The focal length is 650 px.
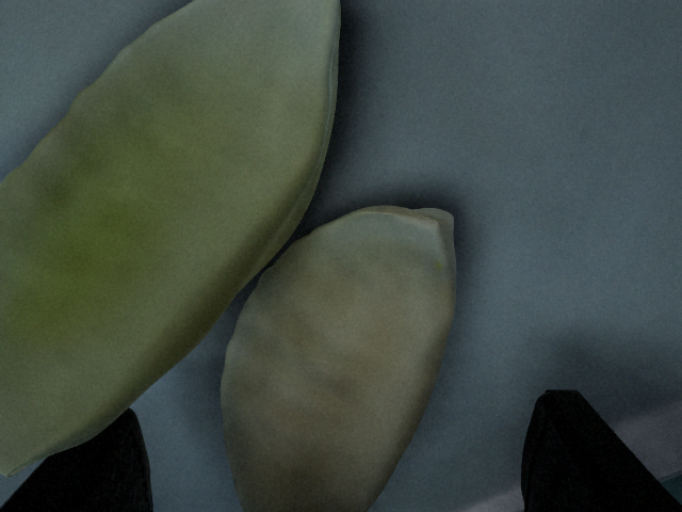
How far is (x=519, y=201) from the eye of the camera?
103 mm

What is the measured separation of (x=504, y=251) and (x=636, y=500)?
0.153ft

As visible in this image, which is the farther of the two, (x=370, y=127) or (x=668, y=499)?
(x=370, y=127)

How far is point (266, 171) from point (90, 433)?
0.113 feet

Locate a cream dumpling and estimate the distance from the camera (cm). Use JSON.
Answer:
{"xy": [360, 326], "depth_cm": 8.9}

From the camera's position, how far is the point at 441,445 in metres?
0.130

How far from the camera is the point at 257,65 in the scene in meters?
0.069

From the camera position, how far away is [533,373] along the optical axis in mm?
123

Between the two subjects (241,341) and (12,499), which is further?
(241,341)

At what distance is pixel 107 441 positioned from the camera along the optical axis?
8.2 centimetres

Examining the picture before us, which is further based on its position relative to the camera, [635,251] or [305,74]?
[635,251]

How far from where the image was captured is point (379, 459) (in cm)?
9.4

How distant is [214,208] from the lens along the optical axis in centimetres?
7.0

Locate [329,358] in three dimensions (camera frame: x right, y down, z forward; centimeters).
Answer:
(-0.2, 1.5, 9.3)

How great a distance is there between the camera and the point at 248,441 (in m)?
0.105

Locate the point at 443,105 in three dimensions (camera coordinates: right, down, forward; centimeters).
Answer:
(1.5, -2.1, 9.1)

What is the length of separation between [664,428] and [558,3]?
0.079 metres

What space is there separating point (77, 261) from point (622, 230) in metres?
0.084
